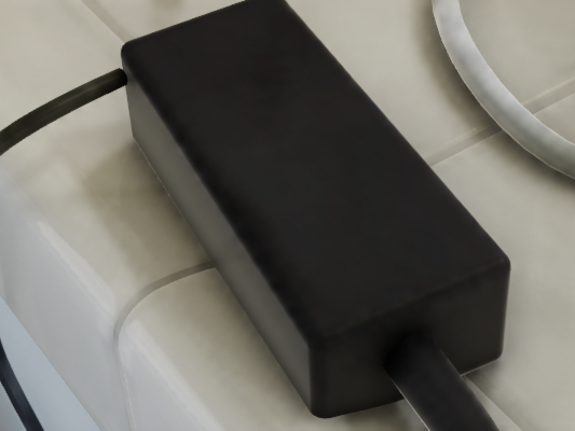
Check whether the spot at pixel (194, 231) lies at a greater depth than the black power adapter at (344, 279). (yes/no) yes
what depth is the spot at pixel (292, 389) at
Answer in centimetres. It's about 30.1 centimeters away.
How much distance separates the camera from the spot at pixel (344, 223) in centimetres? Roughly 30.1 centimeters from the viewpoint.
Please tell me the depth of the spot at pixel (453, 4) as seen from the camera. Answer in centimetres. 38.7 centimeters.
What is the depth value of the spot at pixel (264, 318) in centimetres? Depth: 30.5 centimeters.
Find the distance between the spot at pixel (367, 179) and the camera. Answer in centimetres. The camera is 30.9 centimeters from the spot at pixel (367, 179).
